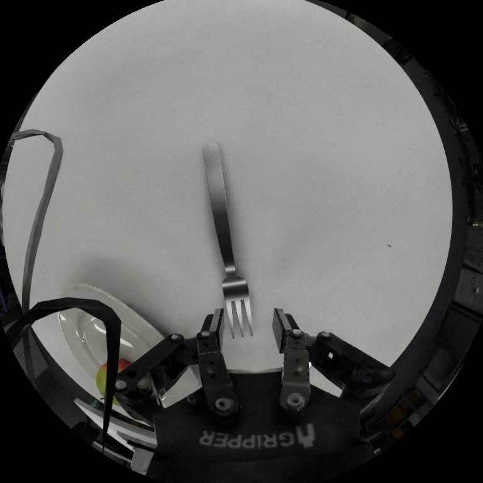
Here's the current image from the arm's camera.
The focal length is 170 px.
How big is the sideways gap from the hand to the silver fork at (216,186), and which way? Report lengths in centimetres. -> About 3 cm to the left, I think.
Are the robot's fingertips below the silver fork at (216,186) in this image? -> Yes.
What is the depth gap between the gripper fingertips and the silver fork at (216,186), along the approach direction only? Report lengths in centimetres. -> The silver fork at (216,186) is 2 cm ahead.
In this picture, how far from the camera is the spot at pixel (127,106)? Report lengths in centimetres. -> 14 cm.
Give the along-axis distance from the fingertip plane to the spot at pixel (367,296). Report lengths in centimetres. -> Approx. 3 cm.
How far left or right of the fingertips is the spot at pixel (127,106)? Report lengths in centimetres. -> Looks like 15 cm to the left.
